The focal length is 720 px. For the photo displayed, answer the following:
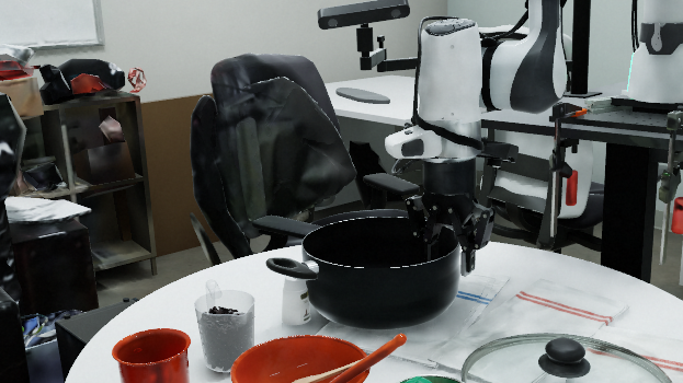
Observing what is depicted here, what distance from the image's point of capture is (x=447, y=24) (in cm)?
94.3

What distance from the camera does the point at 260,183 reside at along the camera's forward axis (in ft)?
7.17

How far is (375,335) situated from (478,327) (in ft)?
0.49

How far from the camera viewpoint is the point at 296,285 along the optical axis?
1.06 meters

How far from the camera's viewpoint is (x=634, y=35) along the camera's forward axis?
4.928 ft

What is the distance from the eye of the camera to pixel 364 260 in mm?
1239

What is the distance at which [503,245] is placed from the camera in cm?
138.1

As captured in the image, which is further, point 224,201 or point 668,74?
point 224,201

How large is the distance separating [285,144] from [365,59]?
0.93 metres

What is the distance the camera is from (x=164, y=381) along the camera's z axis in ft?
2.71

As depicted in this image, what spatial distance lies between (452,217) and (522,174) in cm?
148.1

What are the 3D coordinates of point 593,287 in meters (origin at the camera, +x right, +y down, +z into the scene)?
(0.410, 0.156, 1.174)

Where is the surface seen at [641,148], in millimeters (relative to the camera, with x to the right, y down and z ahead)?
(529, -76, 1272)

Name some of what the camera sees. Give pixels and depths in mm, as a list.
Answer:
- measuring cup (231, 335): 927 mm
- desk chair (252, 155): 2185 mm
- small white bottle (296, 297): 1066 mm
- red-handled spoon (383, 355): 816 mm

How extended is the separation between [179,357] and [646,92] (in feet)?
3.14

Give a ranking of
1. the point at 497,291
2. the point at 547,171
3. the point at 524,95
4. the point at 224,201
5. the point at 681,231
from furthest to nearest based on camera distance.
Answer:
the point at 547,171 → the point at 224,201 → the point at 681,231 → the point at 497,291 → the point at 524,95

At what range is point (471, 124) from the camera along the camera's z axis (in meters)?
0.96

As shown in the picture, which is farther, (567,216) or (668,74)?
(567,216)
